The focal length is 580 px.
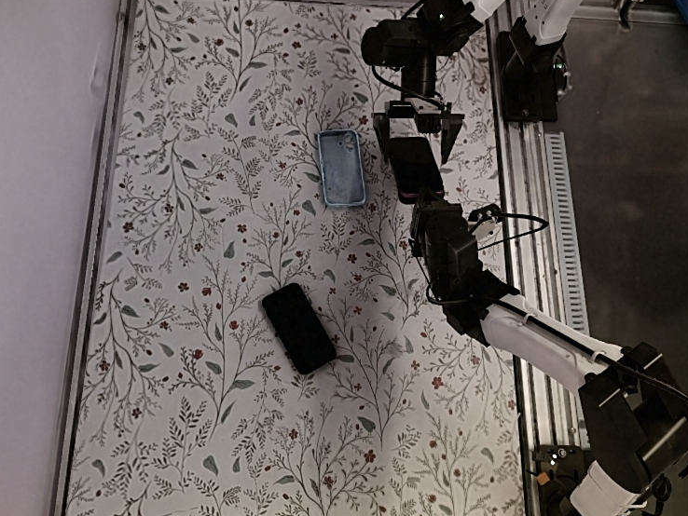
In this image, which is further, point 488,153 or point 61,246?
point 488,153

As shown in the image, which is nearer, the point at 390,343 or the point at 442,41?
the point at 442,41

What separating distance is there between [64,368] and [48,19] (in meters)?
0.535

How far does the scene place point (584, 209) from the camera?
1.104m

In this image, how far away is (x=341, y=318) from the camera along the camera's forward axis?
997mm

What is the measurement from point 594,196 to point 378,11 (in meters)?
0.568

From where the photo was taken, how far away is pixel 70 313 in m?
0.965

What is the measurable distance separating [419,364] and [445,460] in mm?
156

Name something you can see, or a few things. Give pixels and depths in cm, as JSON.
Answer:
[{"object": "light blue phone case", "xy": [346, 194], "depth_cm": 106.3}]

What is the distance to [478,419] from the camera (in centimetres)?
96.6

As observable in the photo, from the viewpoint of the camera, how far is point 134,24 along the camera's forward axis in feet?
3.728

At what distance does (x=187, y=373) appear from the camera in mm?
946

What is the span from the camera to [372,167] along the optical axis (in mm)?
1089

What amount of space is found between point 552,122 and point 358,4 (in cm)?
48.3

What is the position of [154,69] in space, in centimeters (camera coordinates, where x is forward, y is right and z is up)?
(111.0, -36.1, 35.9)

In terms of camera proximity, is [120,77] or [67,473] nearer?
[67,473]

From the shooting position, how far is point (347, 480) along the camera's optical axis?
91.9 centimetres

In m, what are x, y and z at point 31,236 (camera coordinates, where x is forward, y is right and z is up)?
(0.813, -0.435, 0.031)
